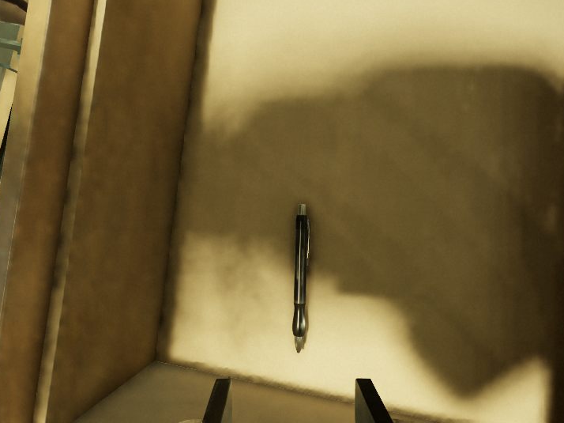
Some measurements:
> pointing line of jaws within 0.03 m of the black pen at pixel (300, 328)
no
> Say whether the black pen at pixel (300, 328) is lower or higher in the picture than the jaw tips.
The black pen at pixel (300, 328) is higher in the picture.
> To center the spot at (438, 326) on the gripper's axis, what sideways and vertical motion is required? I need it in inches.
In gripper coordinates, pointing the fingers straight at the spot at (438, 326) calls for a shift of 5.7 in to the right and 1.2 in down.
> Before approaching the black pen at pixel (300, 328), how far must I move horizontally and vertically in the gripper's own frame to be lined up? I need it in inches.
You'd move 0.7 in to the right and 1.4 in down.
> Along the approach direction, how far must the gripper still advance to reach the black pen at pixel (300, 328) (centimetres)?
About 17.6 cm.
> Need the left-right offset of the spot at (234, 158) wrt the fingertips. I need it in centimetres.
Around 5.0 cm to the left.
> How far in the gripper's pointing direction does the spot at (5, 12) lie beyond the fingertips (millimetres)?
207 mm or so.
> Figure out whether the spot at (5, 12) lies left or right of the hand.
I'd say left.
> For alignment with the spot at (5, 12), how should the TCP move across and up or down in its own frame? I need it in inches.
To center the spot at (5, 12) on the tool axis, the gripper moves 11.2 in to the left and 11.0 in up.
